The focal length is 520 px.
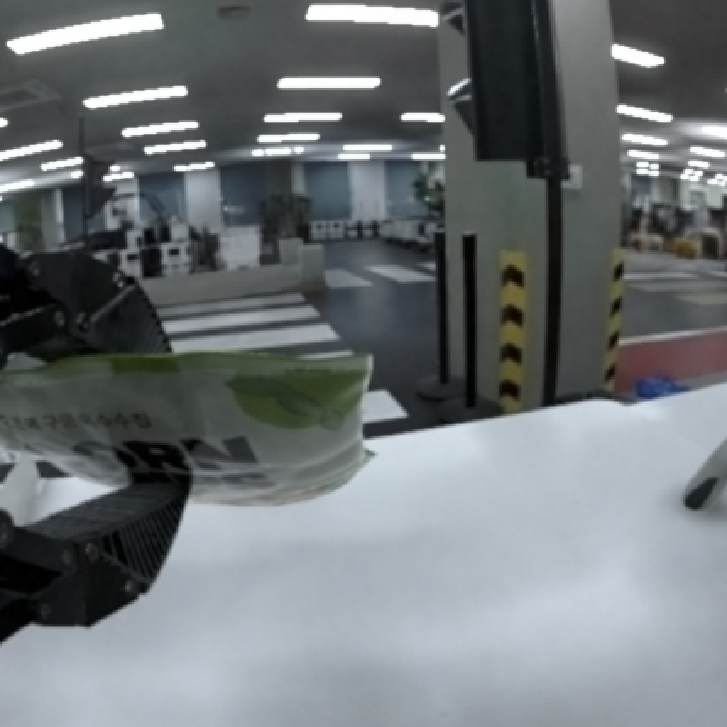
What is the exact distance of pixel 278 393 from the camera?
0.144m

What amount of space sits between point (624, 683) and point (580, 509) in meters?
0.211

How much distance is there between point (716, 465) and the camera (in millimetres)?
396

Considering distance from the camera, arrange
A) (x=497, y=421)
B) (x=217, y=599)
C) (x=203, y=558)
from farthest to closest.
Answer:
(x=497, y=421) > (x=203, y=558) > (x=217, y=599)

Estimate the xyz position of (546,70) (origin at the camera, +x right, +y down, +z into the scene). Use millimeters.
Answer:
(562, -893, 1346)

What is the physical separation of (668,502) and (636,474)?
63mm

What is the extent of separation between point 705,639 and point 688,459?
292mm

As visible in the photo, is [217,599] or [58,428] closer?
[58,428]

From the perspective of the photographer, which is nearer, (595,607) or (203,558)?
(595,607)

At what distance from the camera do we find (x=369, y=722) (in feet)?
0.836

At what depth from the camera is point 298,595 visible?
369mm

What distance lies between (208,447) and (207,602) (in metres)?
0.265

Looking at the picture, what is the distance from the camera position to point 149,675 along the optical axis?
284 mm

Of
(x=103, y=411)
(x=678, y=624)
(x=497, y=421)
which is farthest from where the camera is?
(x=497, y=421)

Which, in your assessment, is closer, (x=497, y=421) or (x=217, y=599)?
(x=217, y=599)

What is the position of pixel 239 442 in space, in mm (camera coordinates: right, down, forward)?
(-38, 24, 157)

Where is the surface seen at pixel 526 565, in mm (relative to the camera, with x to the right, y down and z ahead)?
(133, 163, 386)

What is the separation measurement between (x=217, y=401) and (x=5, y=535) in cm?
7.0

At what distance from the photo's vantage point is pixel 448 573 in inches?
15.19

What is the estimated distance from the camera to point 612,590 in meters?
0.342

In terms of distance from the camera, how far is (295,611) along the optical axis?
352mm

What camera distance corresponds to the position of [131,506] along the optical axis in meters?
0.152

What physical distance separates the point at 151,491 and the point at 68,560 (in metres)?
0.068
